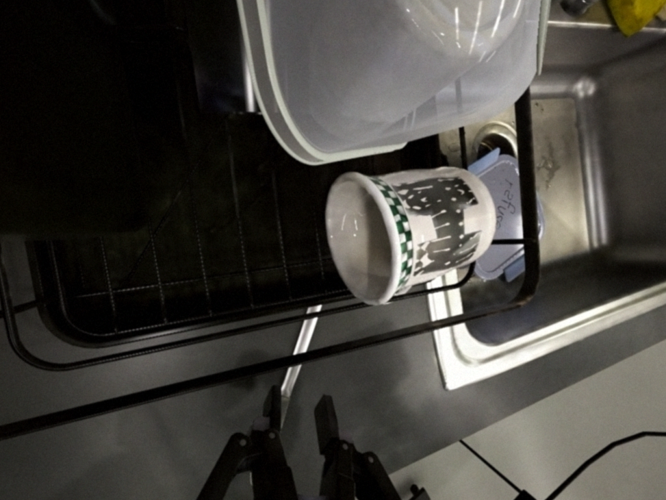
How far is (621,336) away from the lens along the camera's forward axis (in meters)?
0.43

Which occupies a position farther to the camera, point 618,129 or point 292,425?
point 618,129

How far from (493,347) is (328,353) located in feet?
0.93

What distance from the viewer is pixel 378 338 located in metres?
0.16

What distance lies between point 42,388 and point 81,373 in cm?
2.5

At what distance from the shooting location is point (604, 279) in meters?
0.51

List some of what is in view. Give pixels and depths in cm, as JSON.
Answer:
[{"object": "white patterned cup", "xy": [377, 229], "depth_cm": 23.5}]

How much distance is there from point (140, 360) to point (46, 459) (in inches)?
3.47

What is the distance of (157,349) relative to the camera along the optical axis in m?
0.16

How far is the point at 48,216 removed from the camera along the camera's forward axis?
10.1 centimetres

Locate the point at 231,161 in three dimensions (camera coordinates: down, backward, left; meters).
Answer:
(-0.060, -0.203, 0.070)

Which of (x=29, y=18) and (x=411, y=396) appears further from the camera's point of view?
(x=411, y=396)

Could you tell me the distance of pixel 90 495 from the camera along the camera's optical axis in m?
0.22

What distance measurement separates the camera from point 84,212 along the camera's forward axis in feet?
0.39

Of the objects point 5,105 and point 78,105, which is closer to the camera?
point 5,105

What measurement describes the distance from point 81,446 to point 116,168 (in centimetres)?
21.4

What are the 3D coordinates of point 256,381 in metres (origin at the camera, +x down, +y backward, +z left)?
(0.115, -0.258, 0.067)

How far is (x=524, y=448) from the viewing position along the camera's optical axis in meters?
1.58
